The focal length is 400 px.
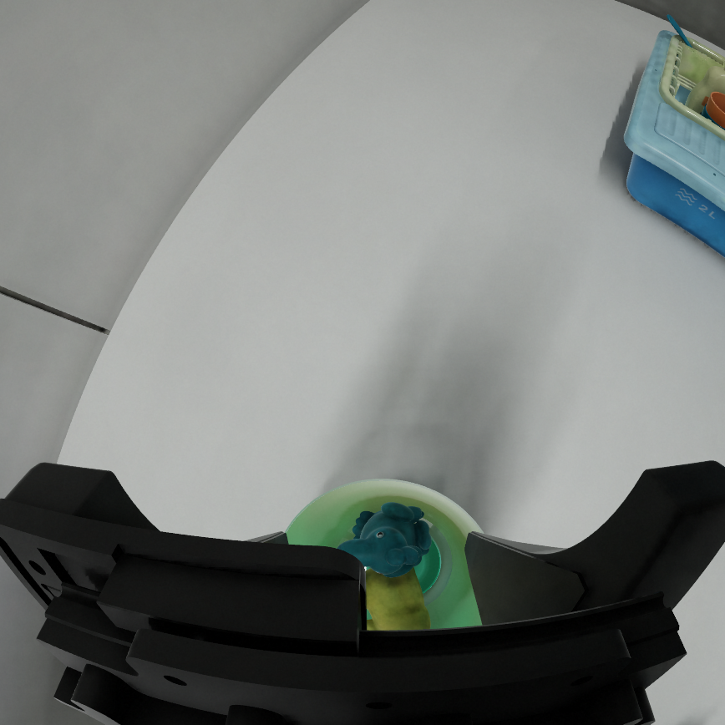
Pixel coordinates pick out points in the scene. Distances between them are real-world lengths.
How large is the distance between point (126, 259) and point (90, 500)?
47.8 centimetres

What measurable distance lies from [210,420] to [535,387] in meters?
0.306

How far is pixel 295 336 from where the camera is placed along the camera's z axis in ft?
1.225

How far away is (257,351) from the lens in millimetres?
380

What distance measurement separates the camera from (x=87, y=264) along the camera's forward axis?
14.76 inches

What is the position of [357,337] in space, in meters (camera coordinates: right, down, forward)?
(-0.005, -0.022, 0.358)

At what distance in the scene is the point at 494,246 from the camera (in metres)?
0.347

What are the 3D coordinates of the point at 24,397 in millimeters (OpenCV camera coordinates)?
(-403, 35, 355)

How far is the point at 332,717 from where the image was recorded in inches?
1.13

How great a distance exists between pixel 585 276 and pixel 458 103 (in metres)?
0.258

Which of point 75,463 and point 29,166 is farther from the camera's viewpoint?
point 75,463

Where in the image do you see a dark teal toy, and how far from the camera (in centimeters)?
(392,530), 24.9 centimeters

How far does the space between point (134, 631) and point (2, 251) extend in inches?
16.97

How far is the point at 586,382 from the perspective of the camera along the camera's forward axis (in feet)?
0.985

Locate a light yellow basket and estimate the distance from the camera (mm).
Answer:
(677, 68), 236 mm

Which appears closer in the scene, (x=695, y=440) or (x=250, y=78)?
(x=695, y=440)

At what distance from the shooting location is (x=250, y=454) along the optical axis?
35.7 centimetres

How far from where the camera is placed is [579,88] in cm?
36.9

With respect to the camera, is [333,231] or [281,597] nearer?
[281,597]
